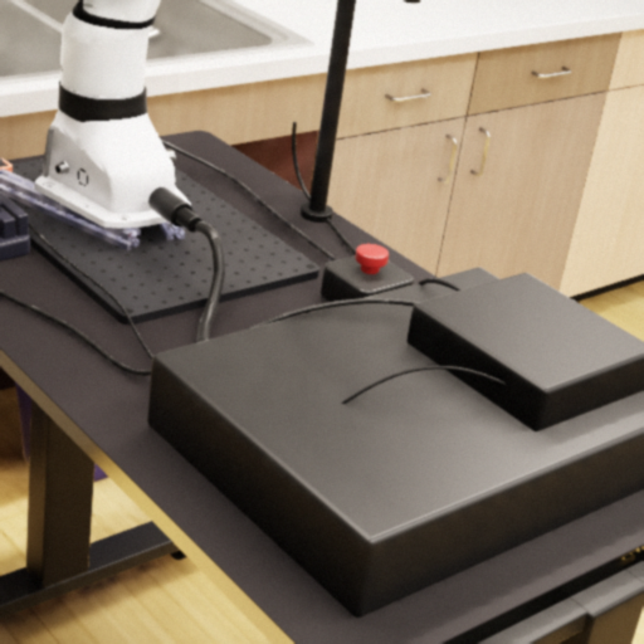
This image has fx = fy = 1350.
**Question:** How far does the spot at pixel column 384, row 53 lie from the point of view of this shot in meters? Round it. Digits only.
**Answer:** 2.6

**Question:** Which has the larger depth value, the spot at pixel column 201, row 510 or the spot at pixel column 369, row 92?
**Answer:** spot at pixel column 369, row 92

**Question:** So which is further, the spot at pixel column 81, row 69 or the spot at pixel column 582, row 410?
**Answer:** spot at pixel column 81, row 69

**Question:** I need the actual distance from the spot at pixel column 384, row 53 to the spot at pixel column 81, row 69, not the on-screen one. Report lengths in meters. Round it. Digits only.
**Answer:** 1.0

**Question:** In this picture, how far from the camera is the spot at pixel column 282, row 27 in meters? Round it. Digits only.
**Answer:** 2.6

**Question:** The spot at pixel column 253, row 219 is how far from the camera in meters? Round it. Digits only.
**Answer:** 1.9

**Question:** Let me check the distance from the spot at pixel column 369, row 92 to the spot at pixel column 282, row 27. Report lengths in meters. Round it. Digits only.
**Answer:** 0.2

